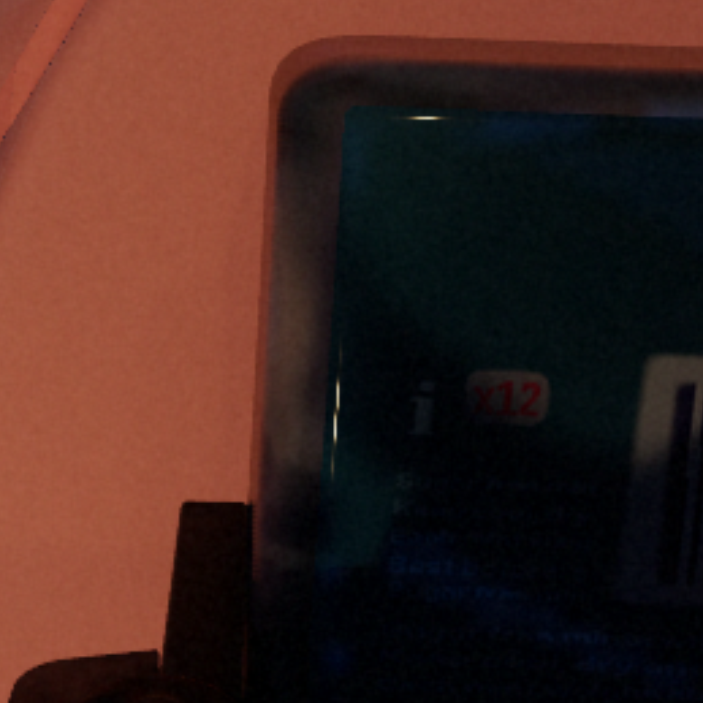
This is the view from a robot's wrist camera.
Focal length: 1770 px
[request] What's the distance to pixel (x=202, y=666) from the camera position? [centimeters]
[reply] That's 13 cm.
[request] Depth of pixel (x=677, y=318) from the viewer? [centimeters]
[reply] Close to 13 cm.
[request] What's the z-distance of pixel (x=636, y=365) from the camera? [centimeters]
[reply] Somewhere near 13 cm.
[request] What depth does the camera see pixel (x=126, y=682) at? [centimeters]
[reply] About 12 cm from the camera.
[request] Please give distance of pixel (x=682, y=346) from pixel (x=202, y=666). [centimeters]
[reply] That's roughly 4 cm.
